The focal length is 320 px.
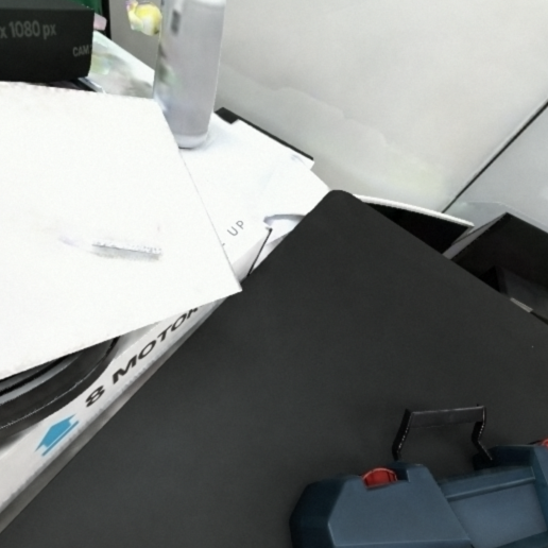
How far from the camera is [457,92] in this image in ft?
3.509

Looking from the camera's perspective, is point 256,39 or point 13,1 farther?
point 256,39

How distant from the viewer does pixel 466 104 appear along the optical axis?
1.082 m

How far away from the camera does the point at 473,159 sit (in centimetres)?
119.0

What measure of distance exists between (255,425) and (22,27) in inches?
17.02

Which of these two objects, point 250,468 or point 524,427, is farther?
point 524,427

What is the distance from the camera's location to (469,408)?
37.1cm

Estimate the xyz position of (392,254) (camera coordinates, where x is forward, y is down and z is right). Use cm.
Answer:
(60.7, -3.9, 22.7)

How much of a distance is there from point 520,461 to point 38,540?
1.519 feet

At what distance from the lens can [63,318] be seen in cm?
21.2

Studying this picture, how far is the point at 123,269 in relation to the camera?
244 mm

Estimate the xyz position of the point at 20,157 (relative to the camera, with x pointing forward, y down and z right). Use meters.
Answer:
(0.230, -0.084, -0.182)

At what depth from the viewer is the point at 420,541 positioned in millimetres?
258

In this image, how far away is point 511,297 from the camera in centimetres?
117.2

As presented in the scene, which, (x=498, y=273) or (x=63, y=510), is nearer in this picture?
(x=63, y=510)

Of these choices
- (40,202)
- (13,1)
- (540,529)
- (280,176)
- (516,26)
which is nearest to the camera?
(40,202)

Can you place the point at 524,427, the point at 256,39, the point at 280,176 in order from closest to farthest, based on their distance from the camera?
1. the point at 524,427
2. the point at 280,176
3. the point at 256,39

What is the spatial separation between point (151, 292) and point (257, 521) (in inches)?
9.48

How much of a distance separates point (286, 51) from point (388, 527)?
54.69 inches

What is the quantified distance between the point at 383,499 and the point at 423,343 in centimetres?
28.4

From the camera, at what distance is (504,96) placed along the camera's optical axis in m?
1.028

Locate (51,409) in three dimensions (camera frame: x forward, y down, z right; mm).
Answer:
(225, 93, -153)

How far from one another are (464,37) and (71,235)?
1.263 meters
